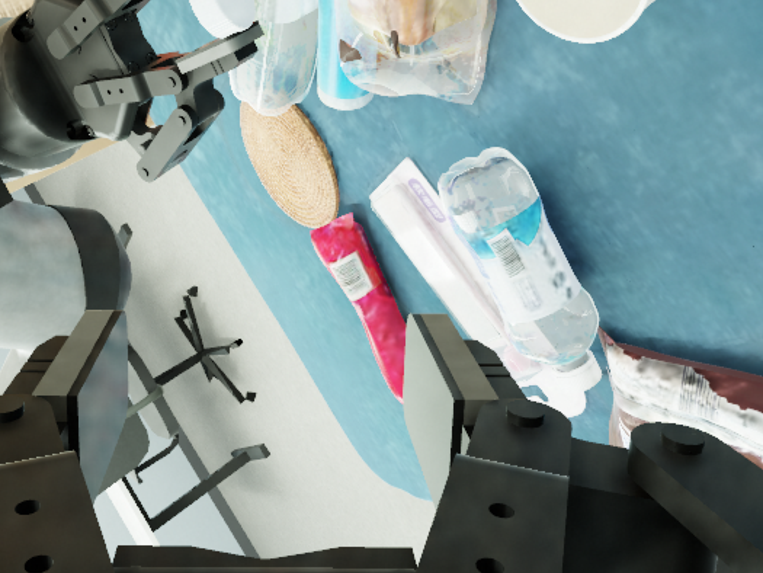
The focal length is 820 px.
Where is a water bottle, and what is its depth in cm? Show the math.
Location: (521, 256)
Edge pixels: (468, 157), (574, 369)
Apparent size = √((574 − 468)² + (369 − 157)²) = 237 px
Physical size ≈ 15.9 cm
Depth = focal length × physical size ÷ apparent size = 820 × 15.9 ÷ 237 = 55.0 cm
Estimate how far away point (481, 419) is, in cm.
10.9
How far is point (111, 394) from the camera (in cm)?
14.0
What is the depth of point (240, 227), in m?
1.021
